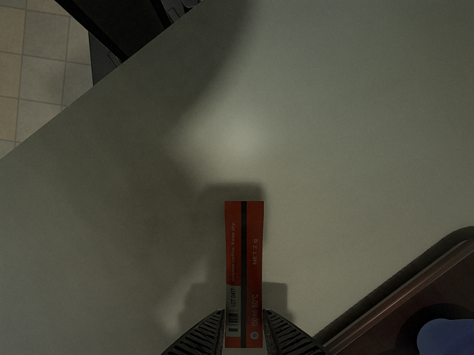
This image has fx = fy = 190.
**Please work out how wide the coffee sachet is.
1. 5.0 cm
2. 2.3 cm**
2. 2.3 cm

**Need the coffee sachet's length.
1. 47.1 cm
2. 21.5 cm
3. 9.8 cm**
3. 9.8 cm

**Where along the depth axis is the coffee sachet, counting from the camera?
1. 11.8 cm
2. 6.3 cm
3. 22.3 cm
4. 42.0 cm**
1. 11.8 cm

